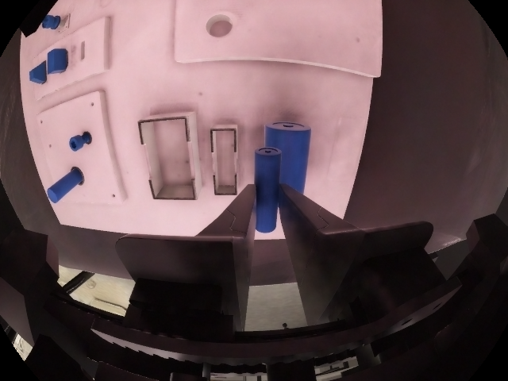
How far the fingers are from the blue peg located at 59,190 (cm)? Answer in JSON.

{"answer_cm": 18.1}

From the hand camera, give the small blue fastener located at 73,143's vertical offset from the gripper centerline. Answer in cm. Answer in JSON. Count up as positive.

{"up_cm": 3.4}

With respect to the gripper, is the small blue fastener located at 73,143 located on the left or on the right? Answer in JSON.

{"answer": "left"}

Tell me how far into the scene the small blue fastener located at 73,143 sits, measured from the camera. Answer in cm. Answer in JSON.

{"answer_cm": 11.5}

